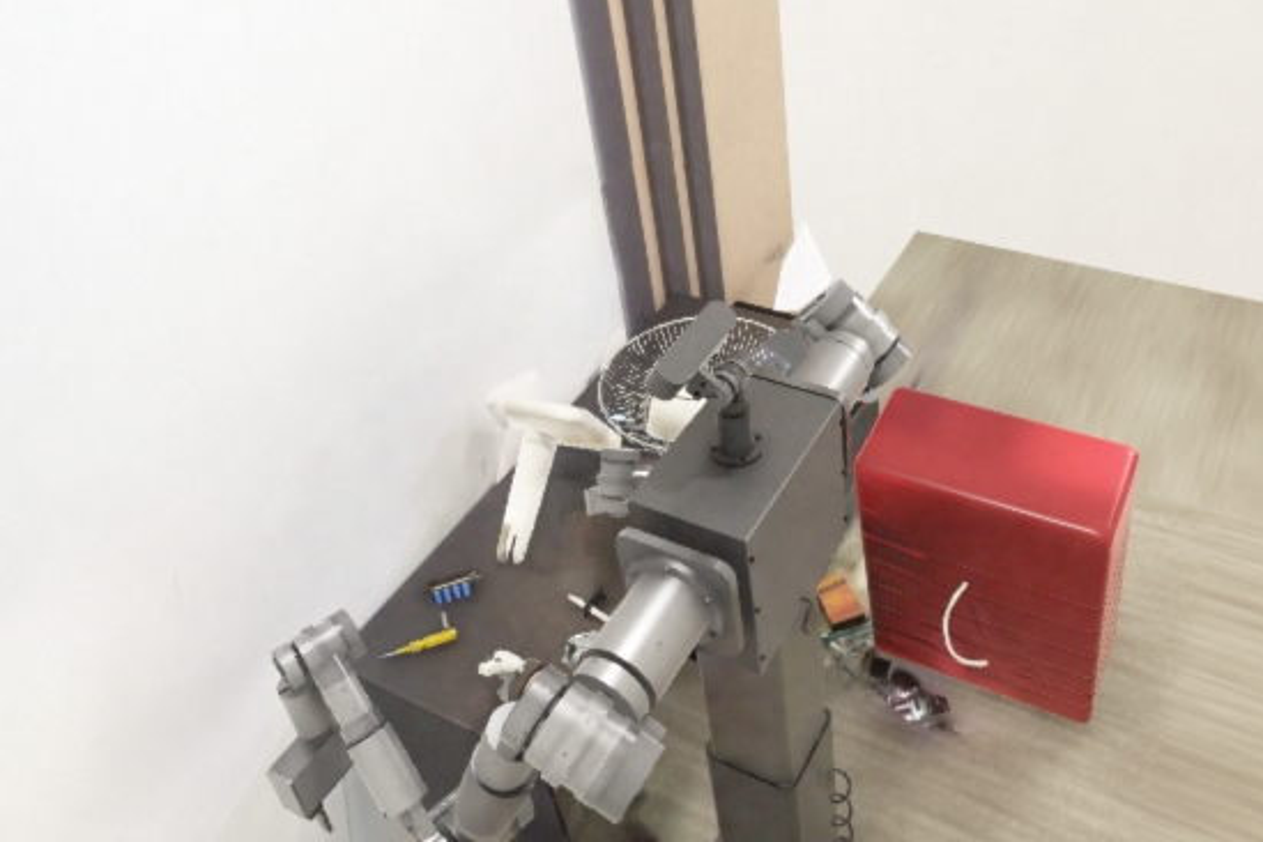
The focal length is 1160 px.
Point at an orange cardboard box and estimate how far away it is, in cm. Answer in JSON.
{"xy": [836, 592], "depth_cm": 296.6}
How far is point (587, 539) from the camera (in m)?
2.137
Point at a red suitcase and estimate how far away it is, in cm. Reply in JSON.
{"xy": [958, 518], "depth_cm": 228.3}
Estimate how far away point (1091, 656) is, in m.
2.393
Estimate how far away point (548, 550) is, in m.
2.122
